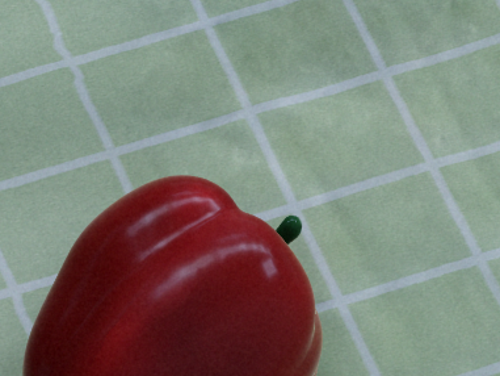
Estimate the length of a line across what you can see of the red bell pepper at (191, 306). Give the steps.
True span ≈ 8.2 cm
Opposite edges: (42, 306), (314, 306)
Span in pixels = 314 − 42 = 272 px
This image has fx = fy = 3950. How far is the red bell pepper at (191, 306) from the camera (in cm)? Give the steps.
Distance = focal length × true span ÷ span in pixels = 3950 × 8.2 ÷ 272 = 119.1 cm
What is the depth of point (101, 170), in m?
1.264
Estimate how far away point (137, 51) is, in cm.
129.3
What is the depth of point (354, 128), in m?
1.278
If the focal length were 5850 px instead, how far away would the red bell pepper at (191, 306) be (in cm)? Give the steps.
Distance = focal length × true span ÷ span in pixels = 5850 × 8.2 ÷ 272 = 176.4 cm
